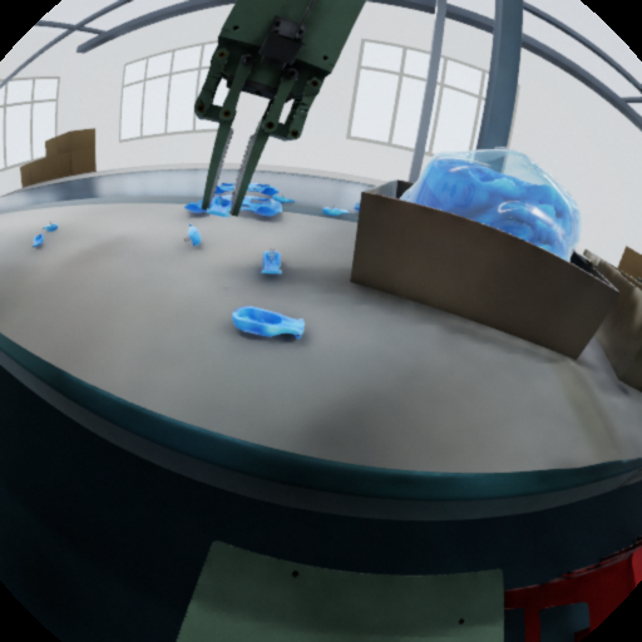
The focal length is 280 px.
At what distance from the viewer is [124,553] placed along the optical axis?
1.496 feet

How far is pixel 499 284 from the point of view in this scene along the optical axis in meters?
0.19

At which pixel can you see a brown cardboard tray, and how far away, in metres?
(475, 270), 0.194 metres

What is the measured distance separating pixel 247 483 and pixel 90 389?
9.5 centimetres

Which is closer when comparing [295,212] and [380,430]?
[380,430]

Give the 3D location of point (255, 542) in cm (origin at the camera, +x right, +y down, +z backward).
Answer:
(-17.8, 60.0, -59.3)

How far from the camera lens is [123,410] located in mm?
107

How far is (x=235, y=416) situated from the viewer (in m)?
0.12

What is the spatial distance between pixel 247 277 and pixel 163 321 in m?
0.08

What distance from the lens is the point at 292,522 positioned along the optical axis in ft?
2.17

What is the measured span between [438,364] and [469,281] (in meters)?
0.08

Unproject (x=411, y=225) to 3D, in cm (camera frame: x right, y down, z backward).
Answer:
(6.7, -7.1, -19.5)

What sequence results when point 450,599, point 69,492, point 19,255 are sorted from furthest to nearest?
point 69,492
point 450,599
point 19,255

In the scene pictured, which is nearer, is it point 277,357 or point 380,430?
point 380,430

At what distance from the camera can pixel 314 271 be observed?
0.828 feet

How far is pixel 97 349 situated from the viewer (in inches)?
5.25

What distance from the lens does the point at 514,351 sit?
7.39 inches

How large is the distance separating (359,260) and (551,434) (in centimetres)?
19.1
